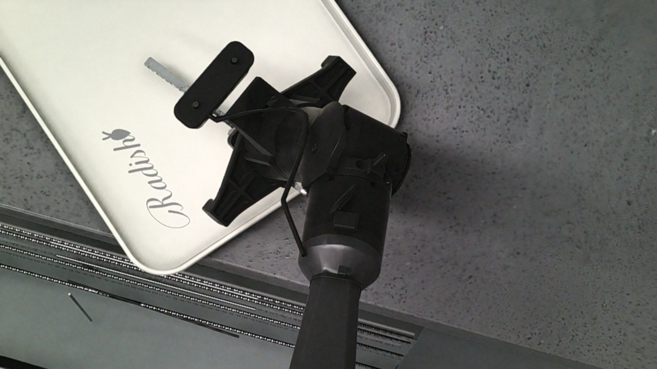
Input: Please tell me the depth of the point at (308, 6) as seen from the camera. Roughly is fine. Say it as you would aloud.
Output: One hundred sixty-nine centimetres.
Input: Estimate depth: the point at (319, 300). Roughly is fine. Say it as you would aloud.
Output: One hundred thirty-three centimetres.
Input: For the log: distance between the point at (319, 300) and the point at (221, 220)? Roughly is fine. Say it as you would aloud.
Output: Twenty-two centimetres.
Input: what depth is the point at (645, 325) at
Roughly is fine. Say it as you would aloud.
Output: One hundred sixty-five centimetres.
Input: What is the depth value of the point at (651, 14)? Roughly is fine. Say it as you would aloud.
Output: One hundred seventy centimetres.
Input: What's the distance to the point at (415, 194) from the camera position? Roughly is fine. Say it as you would aloud.
Output: One hundred sixty-six centimetres.
Input: Compute the depth of the point at (221, 220) in camera coordinates. Roughly is fine. Say it as you would aloud.
Output: One hundred fifty-four centimetres.
Input: The point at (645, 325) and the point at (415, 194): distance? Roughly is fine. Say it as you would aloud.
Output: Twenty-two centimetres.
